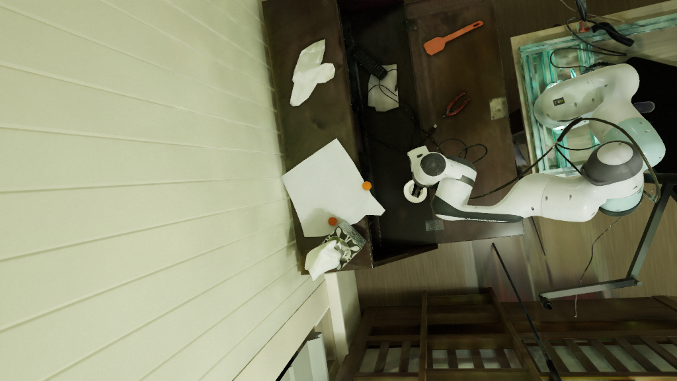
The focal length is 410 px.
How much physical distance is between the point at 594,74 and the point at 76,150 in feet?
4.16

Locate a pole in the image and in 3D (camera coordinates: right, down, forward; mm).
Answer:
(555, 375), at (769, 655, 1465)

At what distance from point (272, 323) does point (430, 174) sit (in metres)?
0.65

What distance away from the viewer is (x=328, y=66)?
146.1 centimetres

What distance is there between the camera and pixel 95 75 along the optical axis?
2.298 ft

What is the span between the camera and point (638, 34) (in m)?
1.50

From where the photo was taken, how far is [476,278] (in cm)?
241.9

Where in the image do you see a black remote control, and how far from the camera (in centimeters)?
[364, 61], 166.4 centimeters

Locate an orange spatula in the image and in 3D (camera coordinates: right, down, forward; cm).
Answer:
(434, 48), at (37.8, -55.7, 162.5)

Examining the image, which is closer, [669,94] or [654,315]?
[669,94]

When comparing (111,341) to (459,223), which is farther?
(459,223)

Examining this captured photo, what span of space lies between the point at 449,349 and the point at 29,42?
1.72m

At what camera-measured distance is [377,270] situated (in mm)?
2536

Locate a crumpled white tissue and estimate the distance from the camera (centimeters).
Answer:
[301,77], 147.7 centimeters

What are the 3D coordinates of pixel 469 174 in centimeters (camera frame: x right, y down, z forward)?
(38.0, -4.5, 119.7)

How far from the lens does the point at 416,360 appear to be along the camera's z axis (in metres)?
1.83

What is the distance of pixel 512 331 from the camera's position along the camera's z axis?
1741 millimetres

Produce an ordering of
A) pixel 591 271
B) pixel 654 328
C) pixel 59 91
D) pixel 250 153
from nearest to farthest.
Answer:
pixel 59 91
pixel 250 153
pixel 654 328
pixel 591 271

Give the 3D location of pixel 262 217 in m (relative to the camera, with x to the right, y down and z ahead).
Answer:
(-0.240, 0.084, 1.298)

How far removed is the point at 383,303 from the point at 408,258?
32.4cm

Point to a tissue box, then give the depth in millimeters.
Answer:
(344,233), 1344 millimeters

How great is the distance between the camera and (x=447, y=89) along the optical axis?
1635mm
